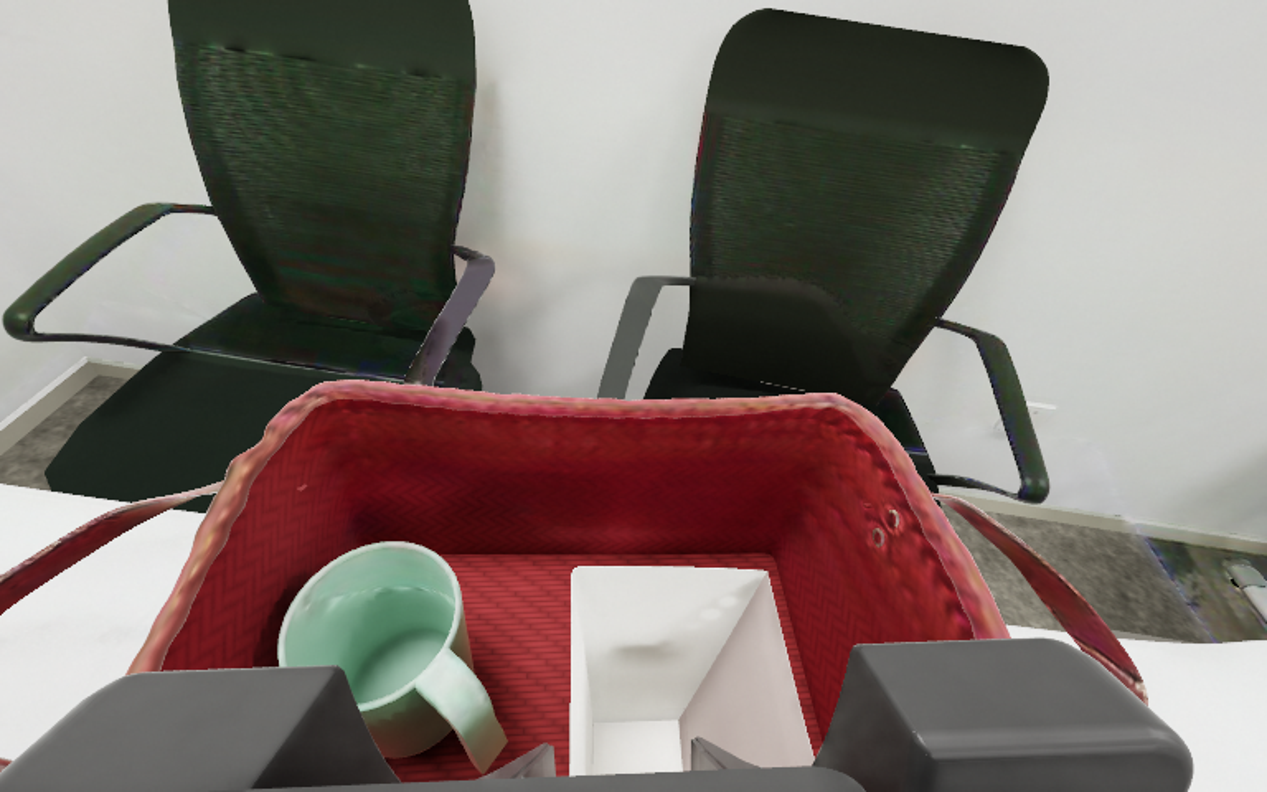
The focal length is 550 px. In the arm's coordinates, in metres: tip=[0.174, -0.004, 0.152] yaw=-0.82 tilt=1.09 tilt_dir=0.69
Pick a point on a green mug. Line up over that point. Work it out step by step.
Green mug: at (406, 678)
Spot straight below the gripper: below the image
Gap right in the image ≈ -0.119 m
Gap up in the image ≈ 0.095 m
Image right, in the arm's axes = (cos(yaw), sin(yaw)) = (cos(-0.82), sin(-0.82)) = (0.682, -0.731)
Image up, in the arm's axes = (-sin(yaw), cos(yaw)) = (0.731, 0.682)
Move = gap right * image right + gap up * image up = -0.119 * (0.682, -0.731) + 0.095 * (0.731, 0.682) = (-0.012, 0.152) m
Goal = tip + move = (0.174, -0.004) + (-0.012, 0.152) = (0.162, 0.148) m
Length of the move = sqrt((-0.012)^2 + 0.152^2) = 0.152 m
Lined up before the move (within 0.02 m)? 0.152 >= 0.02, so no
